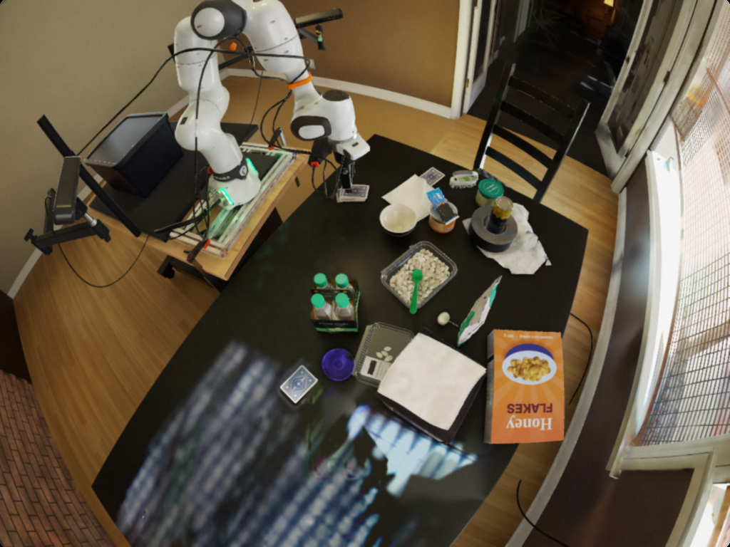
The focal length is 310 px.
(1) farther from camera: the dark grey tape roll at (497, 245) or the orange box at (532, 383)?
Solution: the dark grey tape roll
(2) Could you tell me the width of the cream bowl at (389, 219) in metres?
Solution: 0.113 m
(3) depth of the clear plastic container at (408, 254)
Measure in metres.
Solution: 0.874 m
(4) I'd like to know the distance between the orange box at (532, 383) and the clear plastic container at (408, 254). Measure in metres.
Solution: 0.486 m
